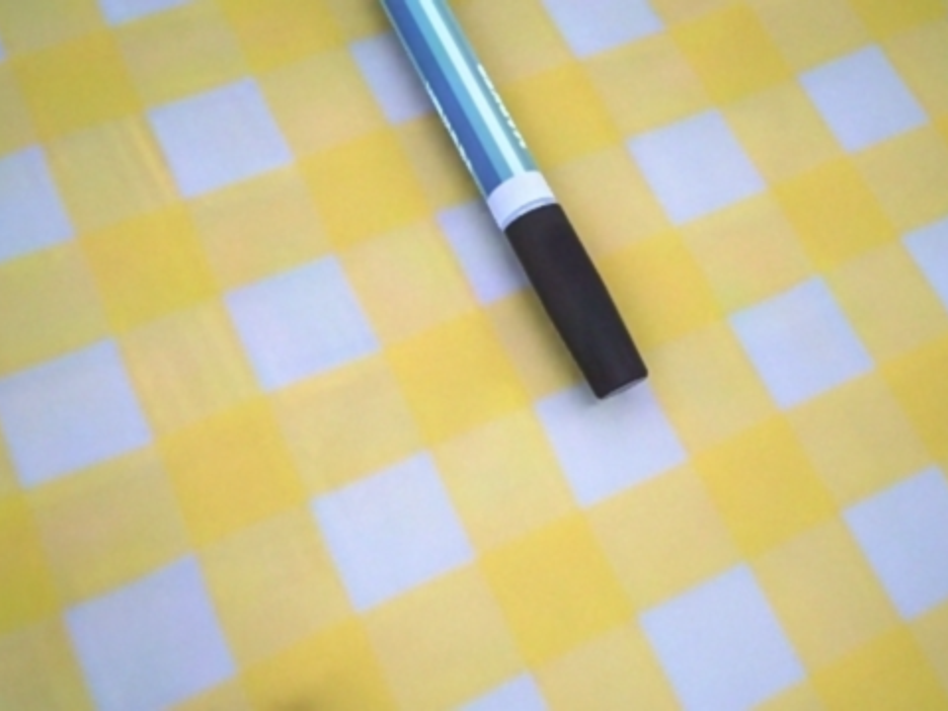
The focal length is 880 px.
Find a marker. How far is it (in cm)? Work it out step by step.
Pixel: (455, 72)
Opposite edges: (440, 115), (493, 87)
Apparent size = sqrt((493 - 440)**2 + (115 - 87)**2) = 60 px
True size ~ 1.5 cm
Distance = focal length * true size / apparent size = 880 * 1.5 / 60 = 22.0 cm
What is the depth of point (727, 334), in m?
0.218
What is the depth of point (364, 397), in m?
0.204
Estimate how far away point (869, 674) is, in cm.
19.5
